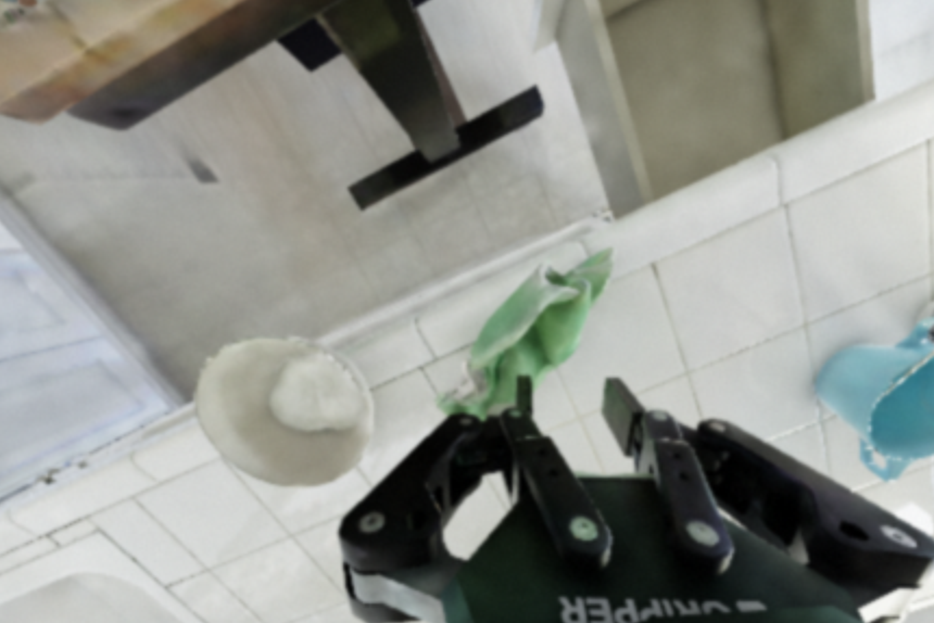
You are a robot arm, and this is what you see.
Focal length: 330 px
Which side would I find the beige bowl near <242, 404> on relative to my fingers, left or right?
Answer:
Left
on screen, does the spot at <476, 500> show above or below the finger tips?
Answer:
Below
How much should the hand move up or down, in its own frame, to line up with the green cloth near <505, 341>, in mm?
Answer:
25 mm up
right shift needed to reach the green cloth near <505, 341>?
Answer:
No
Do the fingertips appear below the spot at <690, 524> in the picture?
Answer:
No
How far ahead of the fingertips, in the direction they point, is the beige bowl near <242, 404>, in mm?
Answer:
About 81 mm
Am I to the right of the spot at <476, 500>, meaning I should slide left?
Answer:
Yes
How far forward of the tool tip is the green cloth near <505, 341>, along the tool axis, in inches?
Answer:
About 0.4 in
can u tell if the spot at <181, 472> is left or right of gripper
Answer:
Left
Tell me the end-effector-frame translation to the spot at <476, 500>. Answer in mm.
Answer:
67 mm left, 190 mm down, 122 mm forward
